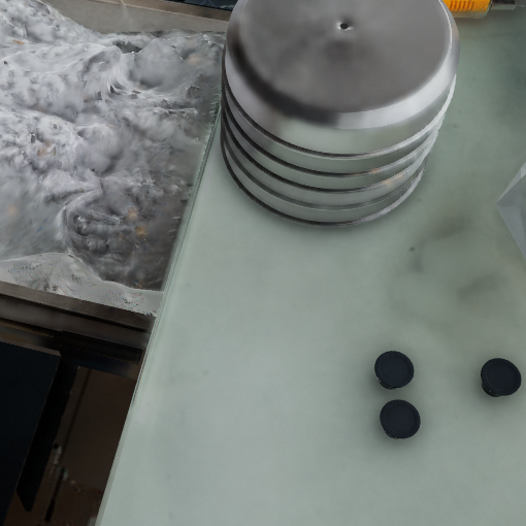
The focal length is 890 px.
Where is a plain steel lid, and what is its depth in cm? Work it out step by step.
Location: (394, 54)
Endpoints: (227, 33), (455, 79)
Span in the image = √((455 - 227)² + (79 - 33)²) = 233 px
True span ≈ 14.7 cm
Depth = focal length × true span / span in the image = 890 × 14.7 / 233 = 56.2 cm
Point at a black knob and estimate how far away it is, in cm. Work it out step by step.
Location: (391, 363)
Endpoints: (387, 351), (401, 387)
Span in the image = √((401 - 387)² + (387 - 351)²) = 39 px
True span ≈ 2.4 cm
Depth = focal length × true span / span in the image = 890 × 2.4 / 39 = 54.8 cm
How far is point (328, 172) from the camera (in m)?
0.582
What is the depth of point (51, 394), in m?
1.264
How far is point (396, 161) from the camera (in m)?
0.584
